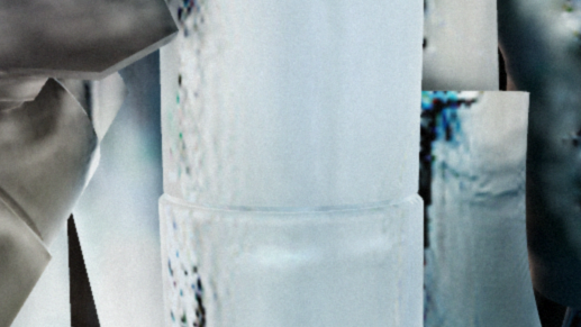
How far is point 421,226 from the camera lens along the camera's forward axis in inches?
3.77

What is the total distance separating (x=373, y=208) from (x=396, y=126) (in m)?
0.01

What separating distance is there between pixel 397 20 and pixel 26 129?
45 millimetres

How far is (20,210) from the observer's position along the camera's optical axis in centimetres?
7.8

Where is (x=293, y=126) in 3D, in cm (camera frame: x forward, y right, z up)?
(8.1, 0.0, 0.4)

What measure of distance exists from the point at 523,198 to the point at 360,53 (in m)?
0.05

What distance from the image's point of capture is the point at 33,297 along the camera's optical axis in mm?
116

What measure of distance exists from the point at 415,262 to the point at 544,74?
0.04 metres

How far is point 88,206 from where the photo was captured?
11.2 cm

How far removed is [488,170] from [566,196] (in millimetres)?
20

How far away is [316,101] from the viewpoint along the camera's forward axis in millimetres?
81

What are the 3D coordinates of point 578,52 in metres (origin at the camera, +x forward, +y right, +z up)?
(0.114, 0.044, 0.017)

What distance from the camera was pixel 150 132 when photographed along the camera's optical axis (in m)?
0.11

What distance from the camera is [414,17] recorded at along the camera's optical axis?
3.52 inches

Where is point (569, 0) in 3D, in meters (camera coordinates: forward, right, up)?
(0.111, 0.042, 0.025)

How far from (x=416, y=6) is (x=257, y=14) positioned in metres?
0.02

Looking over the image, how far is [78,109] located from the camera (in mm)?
85

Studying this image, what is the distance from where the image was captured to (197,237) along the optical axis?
8.6 centimetres
